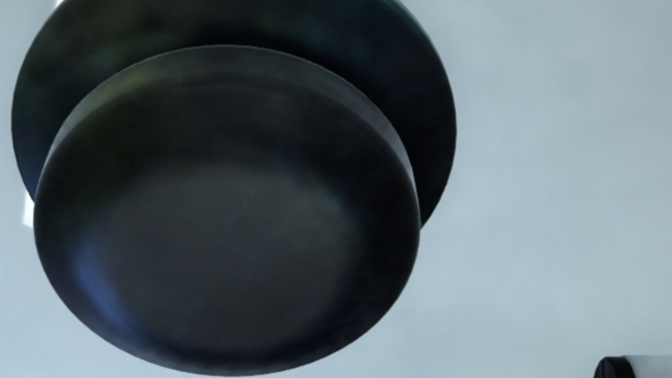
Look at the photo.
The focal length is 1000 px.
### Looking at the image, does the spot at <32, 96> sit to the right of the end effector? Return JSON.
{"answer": false}

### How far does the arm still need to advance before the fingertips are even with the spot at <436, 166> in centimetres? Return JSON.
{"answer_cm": 3.2}

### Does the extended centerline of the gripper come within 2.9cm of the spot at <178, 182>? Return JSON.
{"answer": true}

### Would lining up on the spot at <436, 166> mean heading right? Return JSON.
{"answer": true}

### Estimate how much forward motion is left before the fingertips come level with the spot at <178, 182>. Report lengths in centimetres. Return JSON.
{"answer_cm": 0.9}

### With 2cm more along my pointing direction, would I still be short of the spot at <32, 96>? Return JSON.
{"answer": true}

